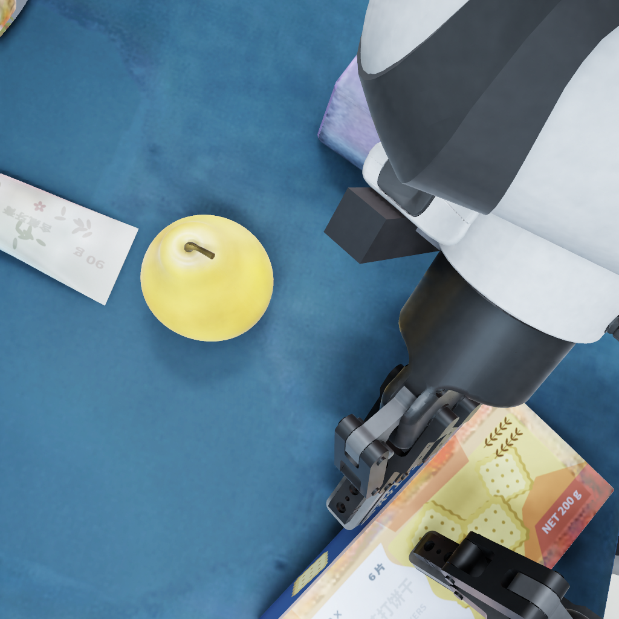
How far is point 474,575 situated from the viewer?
1.102 ft

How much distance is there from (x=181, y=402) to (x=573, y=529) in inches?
9.72

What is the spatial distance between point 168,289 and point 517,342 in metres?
0.183

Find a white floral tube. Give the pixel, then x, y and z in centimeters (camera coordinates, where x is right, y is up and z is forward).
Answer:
[88,256], at (-14.0, 3.3, 43.9)

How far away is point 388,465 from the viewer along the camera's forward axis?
36.2 centimetres

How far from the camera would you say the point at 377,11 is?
0.170 metres

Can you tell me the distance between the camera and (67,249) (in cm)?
43.5

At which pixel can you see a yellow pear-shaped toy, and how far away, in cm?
[187,289], 36.7 cm

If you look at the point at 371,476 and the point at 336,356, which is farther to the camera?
the point at 336,356

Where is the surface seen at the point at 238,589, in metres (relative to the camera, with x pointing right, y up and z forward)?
(-0.043, -0.168, 0.417)

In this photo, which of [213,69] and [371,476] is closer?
[371,476]

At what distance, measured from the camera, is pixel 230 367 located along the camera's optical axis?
444 millimetres

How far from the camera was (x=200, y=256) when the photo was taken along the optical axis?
35.2 centimetres

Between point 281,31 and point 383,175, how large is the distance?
9.19 inches

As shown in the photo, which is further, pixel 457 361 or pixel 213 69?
pixel 213 69

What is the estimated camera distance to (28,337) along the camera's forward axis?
429 mm

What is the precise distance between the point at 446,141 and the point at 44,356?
1.119 feet

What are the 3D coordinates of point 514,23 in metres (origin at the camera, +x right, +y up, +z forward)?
(0.039, 0.054, 0.131)

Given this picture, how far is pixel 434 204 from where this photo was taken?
0.304 m
